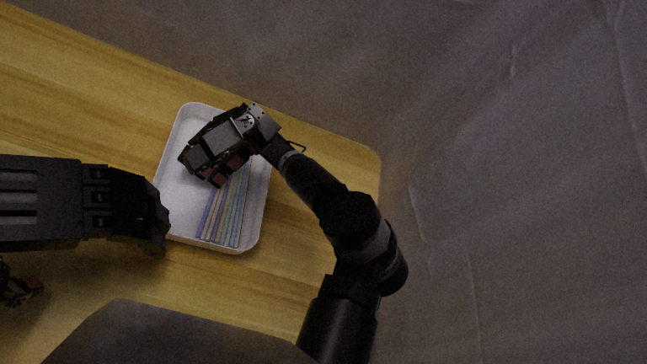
1. distance camera the light blue chopstick located at (241, 197)
Use cm. Answer in JSON.
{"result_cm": 78.9}
2. Please tell me the depth of point (26, 185) as seen from the camera. Use cm. Answer in JSON.
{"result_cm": 47.6}
3. Please report the distance between the lens and point (120, 289). Use cm. Answer in JSON.
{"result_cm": 64.1}
4. How far off is the beige-grey chopstick located at (214, 215) from whoever took this picture in cm? Answer in JSON.
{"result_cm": 74.9}
5. Is the pale yellow chopstick located at (218, 235) at less than 30cm from the camera? Answer in JSON.
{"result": false}
